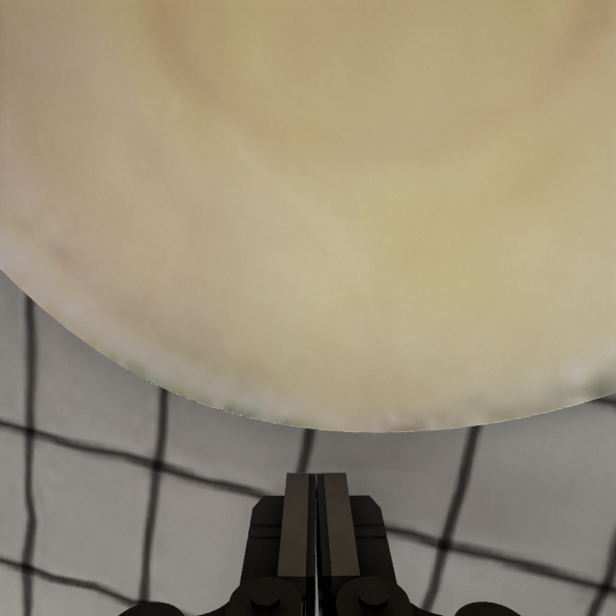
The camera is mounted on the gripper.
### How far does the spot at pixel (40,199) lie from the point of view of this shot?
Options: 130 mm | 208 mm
130 mm

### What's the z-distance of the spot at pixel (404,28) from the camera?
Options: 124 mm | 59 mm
124 mm

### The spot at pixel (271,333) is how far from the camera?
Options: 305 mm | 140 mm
140 mm

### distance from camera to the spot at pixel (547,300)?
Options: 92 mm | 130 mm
130 mm

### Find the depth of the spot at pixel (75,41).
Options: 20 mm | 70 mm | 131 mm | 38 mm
131 mm

